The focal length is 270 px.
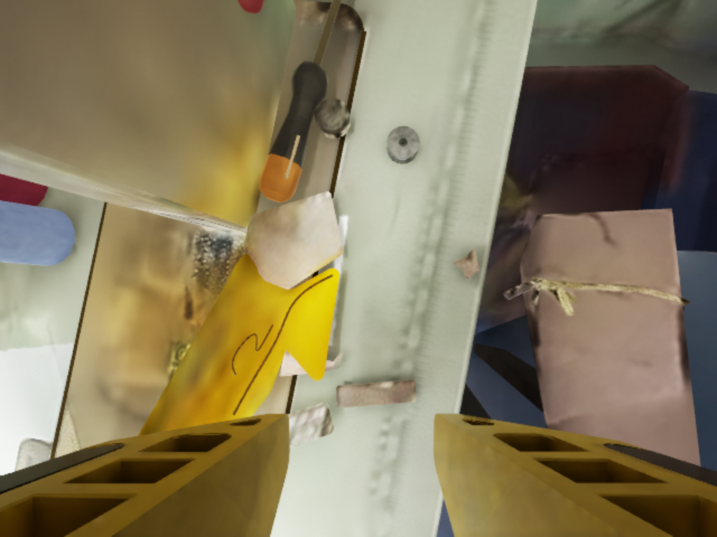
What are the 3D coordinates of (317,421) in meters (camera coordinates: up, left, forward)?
(-0.091, 0.024, 0.160)

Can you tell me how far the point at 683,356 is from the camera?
0.383 metres

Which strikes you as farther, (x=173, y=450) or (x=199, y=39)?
(x=199, y=39)

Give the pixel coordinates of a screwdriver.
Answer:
(272,177)

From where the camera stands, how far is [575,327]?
40.3 cm

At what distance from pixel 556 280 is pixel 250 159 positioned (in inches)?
17.69

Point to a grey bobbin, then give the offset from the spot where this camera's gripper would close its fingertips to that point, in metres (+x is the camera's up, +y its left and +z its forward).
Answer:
[403,153], offset (0.121, -0.029, 0.105)

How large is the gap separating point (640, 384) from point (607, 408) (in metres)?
0.058

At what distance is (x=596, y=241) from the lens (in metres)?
0.404

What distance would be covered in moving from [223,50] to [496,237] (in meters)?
0.611

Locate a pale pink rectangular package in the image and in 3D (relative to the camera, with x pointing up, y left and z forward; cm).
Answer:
[575, 263], at (0.8, -32.8, 40.6)

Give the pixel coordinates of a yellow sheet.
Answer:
[219,386]

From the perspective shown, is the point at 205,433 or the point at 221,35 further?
the point at 221,35

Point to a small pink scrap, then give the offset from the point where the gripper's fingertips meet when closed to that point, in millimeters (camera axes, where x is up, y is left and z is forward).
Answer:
(471, 263), offset (49, -72, 101)

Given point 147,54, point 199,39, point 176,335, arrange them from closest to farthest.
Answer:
point 147,54 < point 199,39 < point 176,335

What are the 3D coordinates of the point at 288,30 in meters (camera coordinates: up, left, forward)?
(0.162, 0.048, 0.182)

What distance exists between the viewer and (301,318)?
171 mm

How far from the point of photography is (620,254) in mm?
399

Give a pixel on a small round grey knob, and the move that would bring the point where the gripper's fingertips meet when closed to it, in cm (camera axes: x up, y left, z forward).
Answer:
[329,122], offset (14.2, 2.0, 10.5)

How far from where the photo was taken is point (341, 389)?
17.3 centimetres

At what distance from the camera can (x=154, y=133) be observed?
10.2 centimetres

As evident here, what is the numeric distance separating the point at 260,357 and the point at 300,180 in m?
0.124

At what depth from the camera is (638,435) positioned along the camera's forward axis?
38.6cm
